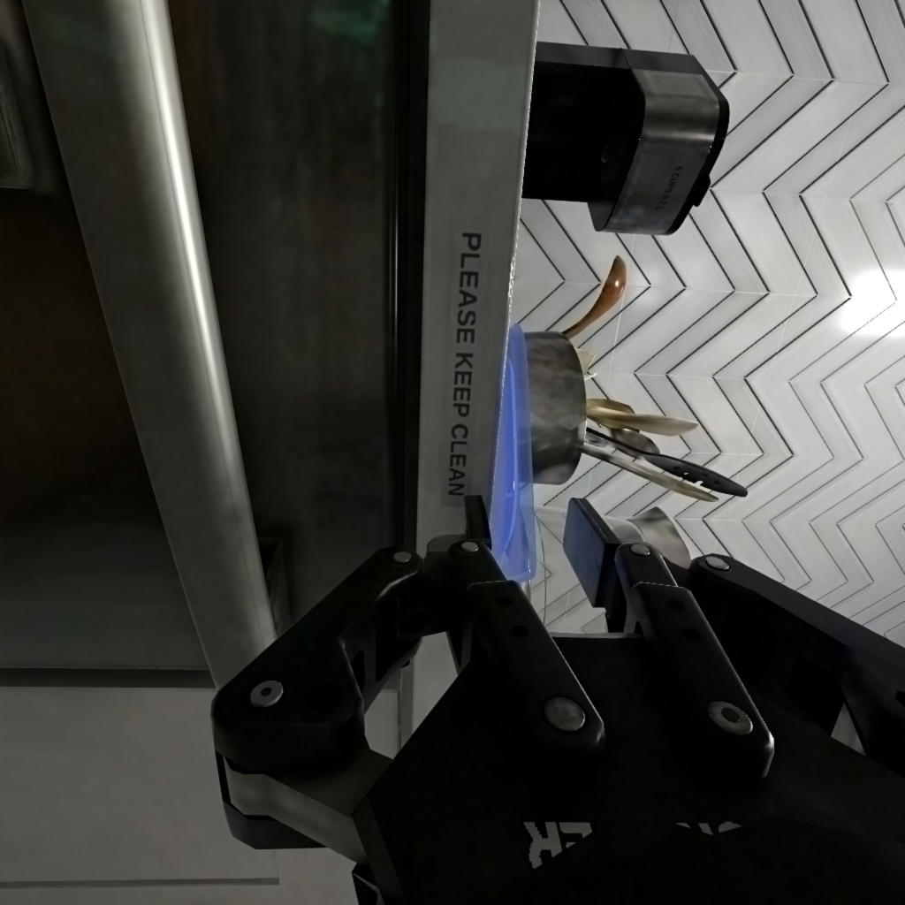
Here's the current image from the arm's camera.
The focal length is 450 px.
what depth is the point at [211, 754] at 258 mm
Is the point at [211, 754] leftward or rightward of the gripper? left
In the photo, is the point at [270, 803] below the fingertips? yes
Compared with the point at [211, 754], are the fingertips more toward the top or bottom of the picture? top
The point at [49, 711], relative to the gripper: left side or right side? left
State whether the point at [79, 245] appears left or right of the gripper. left
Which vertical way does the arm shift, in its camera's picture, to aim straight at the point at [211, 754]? down
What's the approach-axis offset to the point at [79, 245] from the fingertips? 26 mm
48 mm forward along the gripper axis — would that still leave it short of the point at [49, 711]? no
